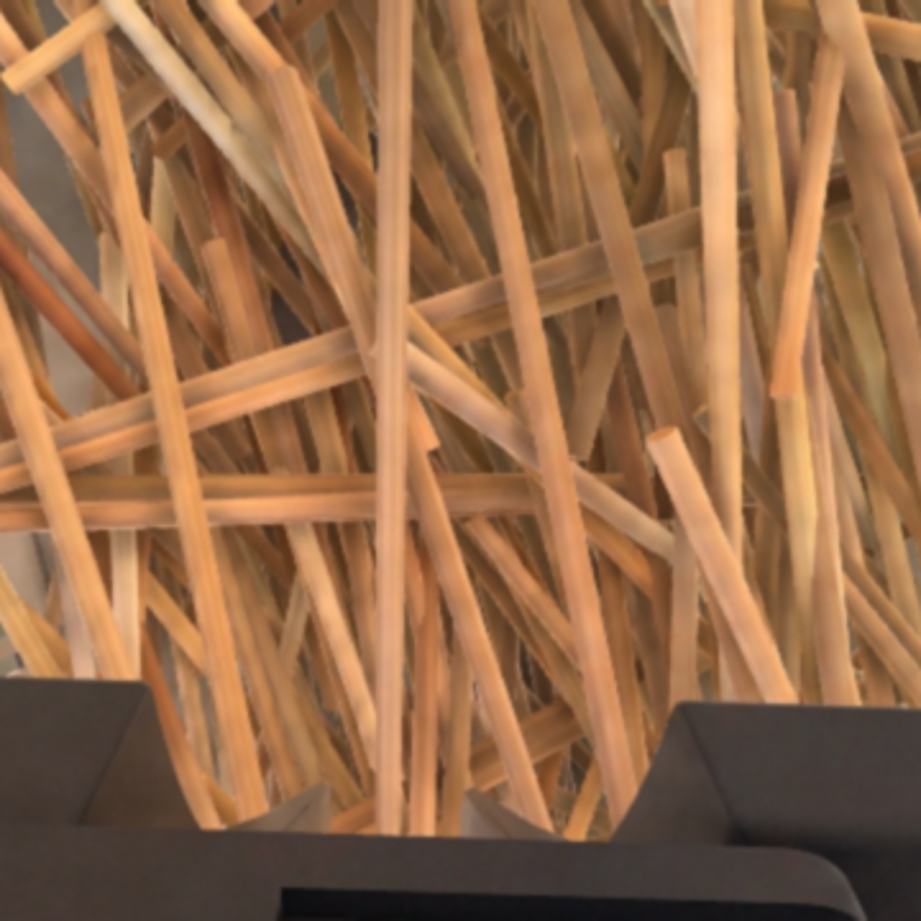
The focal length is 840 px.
**Question:** Should the end effector go left or right so it's aligned with the spot at pixel [891, 103]?
**Answer:** right

**Question:** From the hand camera, give the spot at pixel [891, 103]'s vertical offset from the gripper centerline. Round it.
**Answer:** up by 11 centimeters

**Question:** Would a 5 centimeters advance of the TCP along its approach vector fall short of the spot at pixel [891, 103]?
**Answer:** yes

